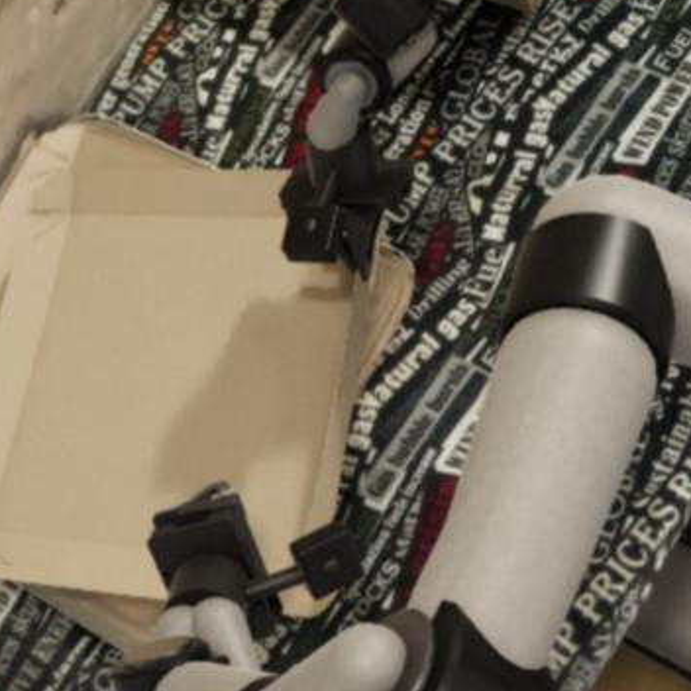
### From this vantage point, how far off is pixel (99, 472)? [cm] Round it.
Close to 119 centimeters.

### distance from camera to pixel (167, 242)? [cm] Round it.
The camera is 127 centimeters from pixel (167, 242).

### how far is it pixel (336, 309) to pixel (99, 472)
[cm] Round it.
About 26 centimeters apart.

### From the camera, how far is pixel (336, 309)? [cm] Round it.
Roughly 119 centimeters.

### What's the straight distance from pixel (275, 391) over to pixel (167, 242)? [cm] Round it.
Straight line: 20 centimeters.

### Give me the range from the camera to pixel (116, 542). [cm] Round it.
I'd estimate 116 centimeters.

### Is pixel (122, 252) less than 56 centimeters from the camera? Yes or no?
No

### Range to pixel (275, 391)? [cm] Round it.
Somewhere near 117 centimeters.

